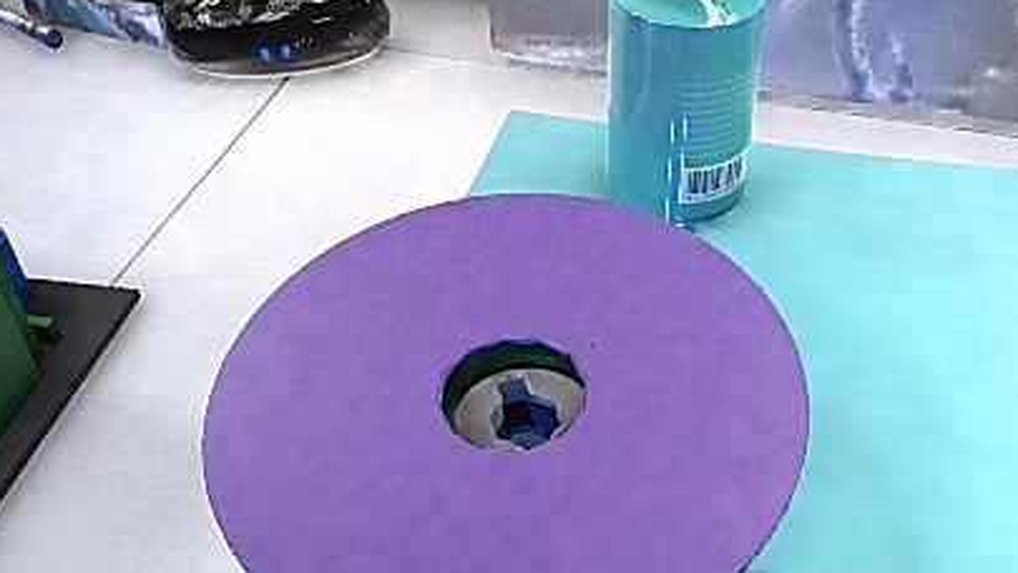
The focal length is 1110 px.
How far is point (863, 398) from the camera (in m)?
0.31
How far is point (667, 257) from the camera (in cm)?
27.2
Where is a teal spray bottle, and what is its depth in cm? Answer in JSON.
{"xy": [687, 51], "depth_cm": 31.5}
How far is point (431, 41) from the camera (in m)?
0.63
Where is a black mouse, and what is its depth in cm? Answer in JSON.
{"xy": [212, 38], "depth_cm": 57.4}
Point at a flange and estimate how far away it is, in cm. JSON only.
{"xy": [358, 370], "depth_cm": 24.6}
